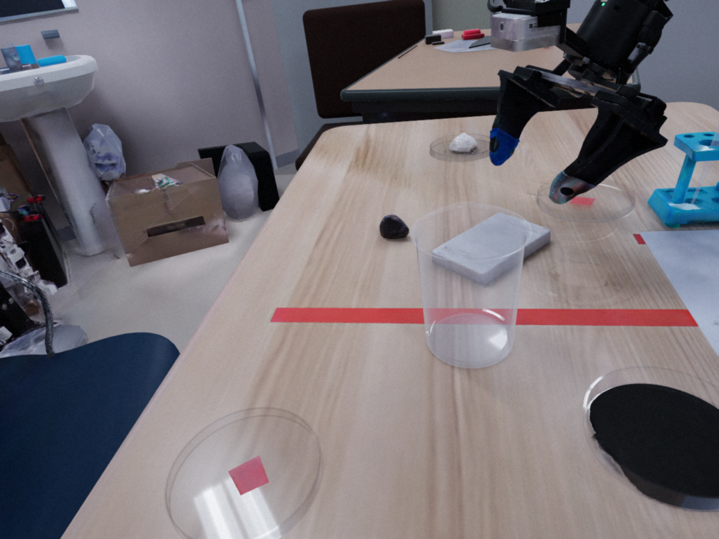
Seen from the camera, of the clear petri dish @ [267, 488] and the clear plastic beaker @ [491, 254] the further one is the clear plastic beaker.
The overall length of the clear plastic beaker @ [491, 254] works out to 116 millimeters.
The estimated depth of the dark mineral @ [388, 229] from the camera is 505 millimeters.
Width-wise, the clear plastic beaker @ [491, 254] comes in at 65 millimeters.
